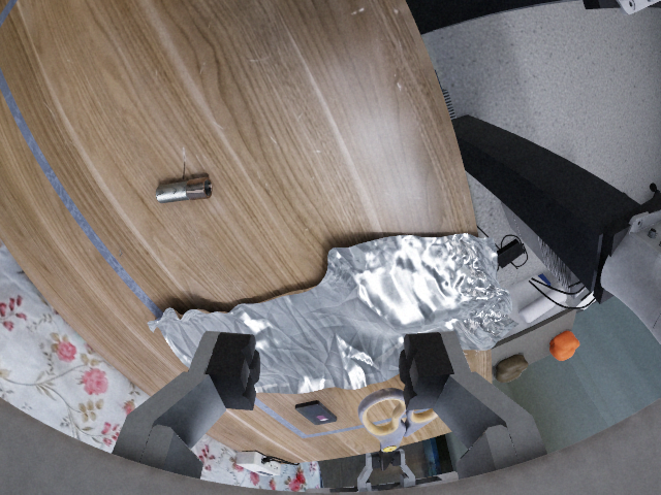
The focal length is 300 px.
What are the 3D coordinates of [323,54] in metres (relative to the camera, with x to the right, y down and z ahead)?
(-0.006, -0.181, 0.243)

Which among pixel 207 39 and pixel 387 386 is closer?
pixel 207 39

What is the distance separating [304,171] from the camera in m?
0.308

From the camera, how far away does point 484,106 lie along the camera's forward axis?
103.6cm

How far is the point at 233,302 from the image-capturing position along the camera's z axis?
1.332 feet

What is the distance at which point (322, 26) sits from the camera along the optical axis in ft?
0.748

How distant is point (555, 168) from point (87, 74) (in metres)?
0.852

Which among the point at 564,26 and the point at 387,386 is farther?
the point at 564,26

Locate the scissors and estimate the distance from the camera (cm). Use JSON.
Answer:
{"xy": [411, 425], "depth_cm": 24.0}

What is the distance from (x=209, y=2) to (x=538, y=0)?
417 millimetres

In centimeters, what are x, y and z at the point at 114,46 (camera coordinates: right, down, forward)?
(-23.2, -21.6, 21.6)

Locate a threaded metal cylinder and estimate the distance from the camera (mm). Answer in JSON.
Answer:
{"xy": [202, 189], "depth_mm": 290}

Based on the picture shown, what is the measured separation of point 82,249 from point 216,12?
37.7 cm

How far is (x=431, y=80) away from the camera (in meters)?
0.256

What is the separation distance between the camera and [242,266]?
372 mm

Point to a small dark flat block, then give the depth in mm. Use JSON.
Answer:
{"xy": [318, 414], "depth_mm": 569}

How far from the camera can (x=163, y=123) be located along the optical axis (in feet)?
0.887

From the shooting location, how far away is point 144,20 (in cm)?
20.6

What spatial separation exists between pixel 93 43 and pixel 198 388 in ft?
1.236

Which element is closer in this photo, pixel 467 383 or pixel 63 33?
pixel 467 383
